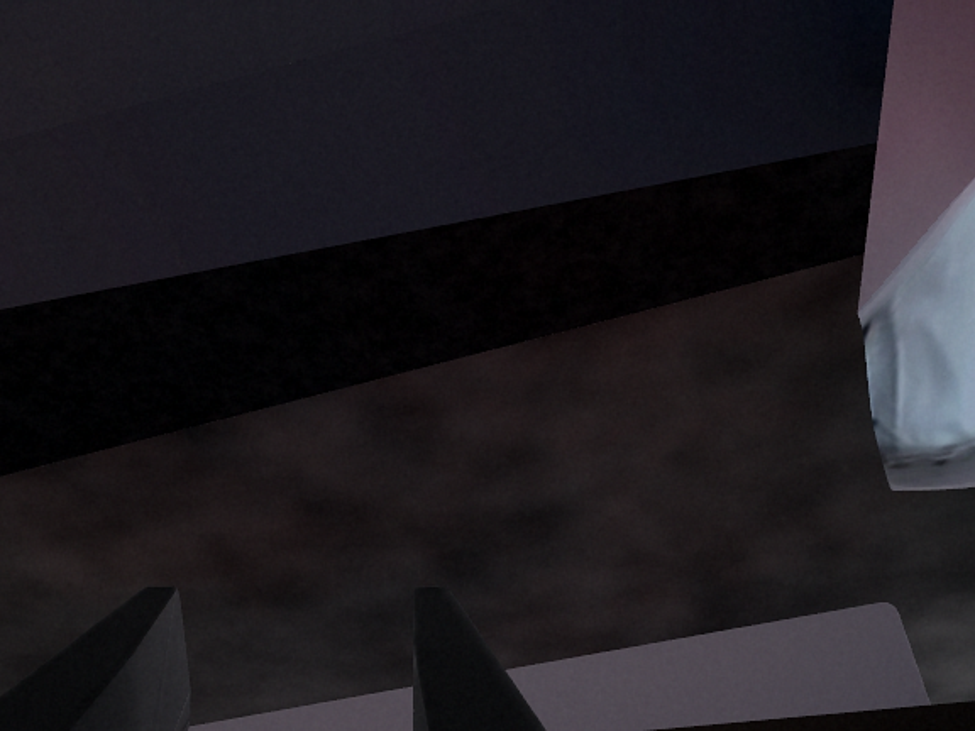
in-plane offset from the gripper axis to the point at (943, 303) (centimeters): right: 22.1 and down: 10.9
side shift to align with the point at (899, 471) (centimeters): right: 22.0
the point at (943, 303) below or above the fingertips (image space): above
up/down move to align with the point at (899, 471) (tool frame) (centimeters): down: 18.7
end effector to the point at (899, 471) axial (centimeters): 32.1
